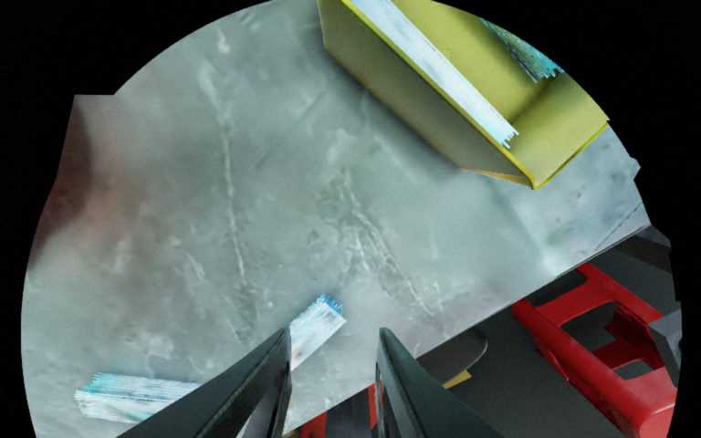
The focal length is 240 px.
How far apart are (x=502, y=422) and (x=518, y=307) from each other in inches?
32.23

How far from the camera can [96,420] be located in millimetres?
224

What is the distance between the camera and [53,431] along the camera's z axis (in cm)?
22.9

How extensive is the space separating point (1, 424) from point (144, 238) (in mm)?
200

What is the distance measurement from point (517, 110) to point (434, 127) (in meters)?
0.06

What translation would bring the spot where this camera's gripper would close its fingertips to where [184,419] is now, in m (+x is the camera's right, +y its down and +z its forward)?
(-0.025, -0.011, -0.050)

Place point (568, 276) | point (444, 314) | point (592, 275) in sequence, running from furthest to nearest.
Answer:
point (568, 276) → point (592, 275) → point (444, 314)

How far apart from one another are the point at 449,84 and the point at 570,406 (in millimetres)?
1993

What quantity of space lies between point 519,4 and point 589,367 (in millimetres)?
1218

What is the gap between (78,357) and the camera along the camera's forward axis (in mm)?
199

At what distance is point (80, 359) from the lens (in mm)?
200

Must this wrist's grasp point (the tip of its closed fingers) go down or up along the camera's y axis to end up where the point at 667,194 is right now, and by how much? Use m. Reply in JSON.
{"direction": "up", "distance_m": 0.050}

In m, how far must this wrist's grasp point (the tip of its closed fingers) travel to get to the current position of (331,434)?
0.29

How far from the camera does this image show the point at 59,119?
0.01 m

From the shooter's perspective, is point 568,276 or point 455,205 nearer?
point 455,205

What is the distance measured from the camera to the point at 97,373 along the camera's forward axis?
0.672 ft

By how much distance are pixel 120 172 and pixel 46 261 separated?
0.310 feet

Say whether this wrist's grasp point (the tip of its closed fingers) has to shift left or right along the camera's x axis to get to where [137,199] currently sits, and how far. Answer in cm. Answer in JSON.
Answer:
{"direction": "left", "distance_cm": 13.0}

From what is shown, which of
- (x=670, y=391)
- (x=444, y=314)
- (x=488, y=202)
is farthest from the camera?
(x=670, y=391)

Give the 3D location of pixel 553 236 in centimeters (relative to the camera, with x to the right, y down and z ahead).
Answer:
(13.7, 1.2, 16.3)

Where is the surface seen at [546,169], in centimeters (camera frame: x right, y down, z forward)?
(7.5, -1.9, 9.3)

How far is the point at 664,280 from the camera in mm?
1056

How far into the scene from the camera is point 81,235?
16.4cm

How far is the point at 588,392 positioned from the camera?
0.97m

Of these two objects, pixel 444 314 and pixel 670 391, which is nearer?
pixel 444 314

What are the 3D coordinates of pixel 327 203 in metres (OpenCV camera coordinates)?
(-0.015, -0.010, 0.156)

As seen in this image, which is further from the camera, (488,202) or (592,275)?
(592,275)
